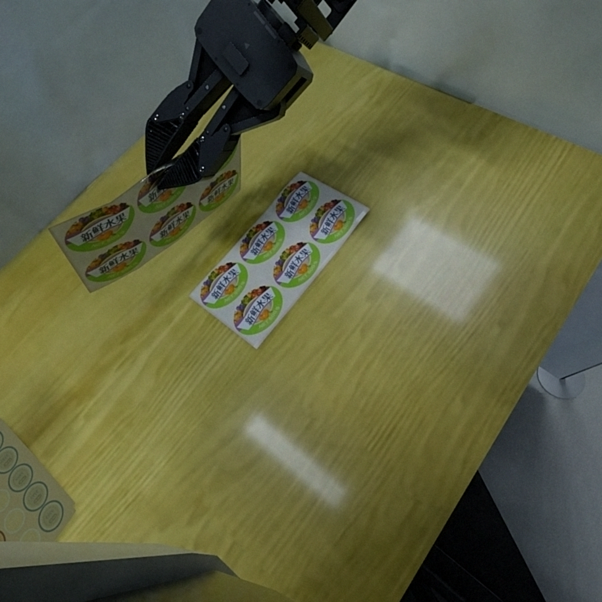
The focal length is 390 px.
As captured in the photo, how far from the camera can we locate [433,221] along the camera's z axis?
47.3 cm

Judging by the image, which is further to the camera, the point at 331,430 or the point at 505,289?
the point at 505,289

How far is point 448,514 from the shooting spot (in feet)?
1.173

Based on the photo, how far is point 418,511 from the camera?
1.185ft

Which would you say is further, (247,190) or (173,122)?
(247,190)

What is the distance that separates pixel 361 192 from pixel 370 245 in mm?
78

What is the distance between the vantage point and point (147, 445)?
0.413m

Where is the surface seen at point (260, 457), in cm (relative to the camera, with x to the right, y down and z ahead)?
(-4.1, 15.8, 39.5)

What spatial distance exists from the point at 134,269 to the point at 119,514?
0.252 m

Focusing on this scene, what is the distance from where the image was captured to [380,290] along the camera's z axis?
0.448 meters

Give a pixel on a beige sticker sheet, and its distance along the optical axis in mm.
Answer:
[3, 422], 439 mm

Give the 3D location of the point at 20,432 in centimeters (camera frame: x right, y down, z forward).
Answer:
(-31.2, 14.7, 43.5)

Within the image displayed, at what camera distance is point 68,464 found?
0.416 metres

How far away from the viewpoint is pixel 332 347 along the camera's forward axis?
42.9cm

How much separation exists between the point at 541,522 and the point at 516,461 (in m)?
0.142

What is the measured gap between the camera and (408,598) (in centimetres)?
59.1

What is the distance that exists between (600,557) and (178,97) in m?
1.267

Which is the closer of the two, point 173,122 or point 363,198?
point 173,122

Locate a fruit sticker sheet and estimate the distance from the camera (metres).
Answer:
(246, 300), 0.460 metres
